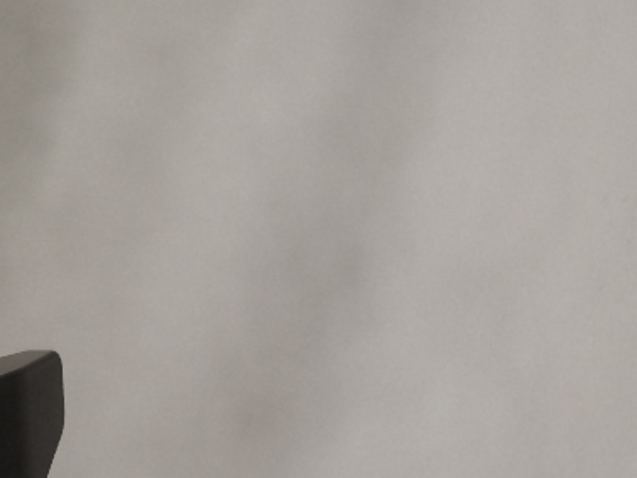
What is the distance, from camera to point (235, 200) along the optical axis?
19.1 cm

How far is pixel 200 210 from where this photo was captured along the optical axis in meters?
0.184

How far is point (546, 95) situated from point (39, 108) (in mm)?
170

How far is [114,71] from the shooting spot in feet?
0.544

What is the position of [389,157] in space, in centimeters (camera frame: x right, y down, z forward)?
(1.9, -2.2, 22.2)

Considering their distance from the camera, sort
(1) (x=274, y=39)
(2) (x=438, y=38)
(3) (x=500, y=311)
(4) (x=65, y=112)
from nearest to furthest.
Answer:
(4) (x=65, y=112)
(1) (x=274, y=39)
(2) (x=438, y=38)
(3) (x=500, y=311)

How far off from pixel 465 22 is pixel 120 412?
0.143 meters

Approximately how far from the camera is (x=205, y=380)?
192 millimetres

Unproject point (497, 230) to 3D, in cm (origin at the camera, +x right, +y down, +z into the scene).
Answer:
(5.6, -0.3, 25.9)

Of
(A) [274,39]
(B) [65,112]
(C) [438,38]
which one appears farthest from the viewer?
(C) [438,38]

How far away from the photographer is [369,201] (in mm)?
220

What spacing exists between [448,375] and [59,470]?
12.4 centimetres

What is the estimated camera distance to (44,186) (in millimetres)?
160

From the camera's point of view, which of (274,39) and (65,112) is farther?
(274,39)

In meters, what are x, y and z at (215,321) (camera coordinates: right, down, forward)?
(-0.024, 0.019, 0.192)

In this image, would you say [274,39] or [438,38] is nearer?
[274,39]

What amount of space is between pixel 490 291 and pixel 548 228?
1.36 inches

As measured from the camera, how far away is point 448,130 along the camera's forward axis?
237 millimetres

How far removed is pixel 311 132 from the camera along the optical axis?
20.3 centimetres

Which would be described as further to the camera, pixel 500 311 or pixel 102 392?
pixel 500 311

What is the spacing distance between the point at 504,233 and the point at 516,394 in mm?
57

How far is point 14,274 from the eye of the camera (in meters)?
0.158

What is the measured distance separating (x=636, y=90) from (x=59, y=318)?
22.9 cm
